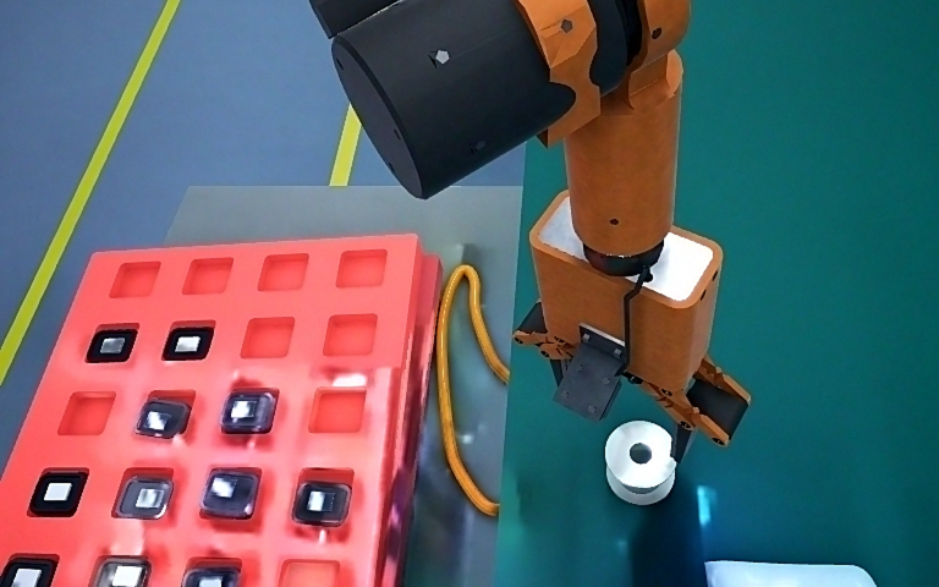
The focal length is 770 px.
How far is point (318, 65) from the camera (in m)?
2.108
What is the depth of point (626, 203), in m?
0.296
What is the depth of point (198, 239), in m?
0.948
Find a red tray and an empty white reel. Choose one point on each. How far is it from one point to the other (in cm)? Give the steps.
Red tray: at (427, 318), depth: about 76.6 cm
Empty white reel: at (637, 465), depth: about 54.1 cm
Offset across the image: about 18.6 cm
Depth offset = 76.6 - 54.1 = 22.5 cm
Straight-line distance = sqrt(offset across the image^2 + depth offset^2) = sqrt(18.6^2 + 22.5^2) = 29.2 cm
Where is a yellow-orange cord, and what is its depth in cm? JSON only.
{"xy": [441, 360], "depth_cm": 78.2}
